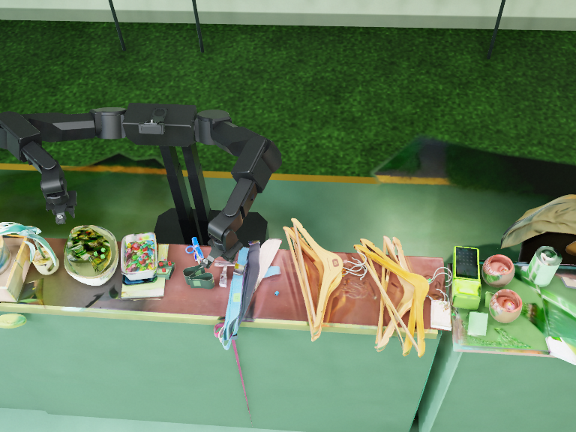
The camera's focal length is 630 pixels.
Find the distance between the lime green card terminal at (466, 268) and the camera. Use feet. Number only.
7.0
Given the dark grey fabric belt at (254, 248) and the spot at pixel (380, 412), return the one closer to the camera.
dark grey fabric belt at (254, 248)
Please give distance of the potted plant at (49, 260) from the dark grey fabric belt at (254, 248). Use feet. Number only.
2.4
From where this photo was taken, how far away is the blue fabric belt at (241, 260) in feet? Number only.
7.4
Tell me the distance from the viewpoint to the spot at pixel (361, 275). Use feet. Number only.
7.1
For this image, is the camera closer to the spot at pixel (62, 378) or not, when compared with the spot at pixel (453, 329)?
No.
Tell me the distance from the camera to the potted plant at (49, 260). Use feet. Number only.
7.3
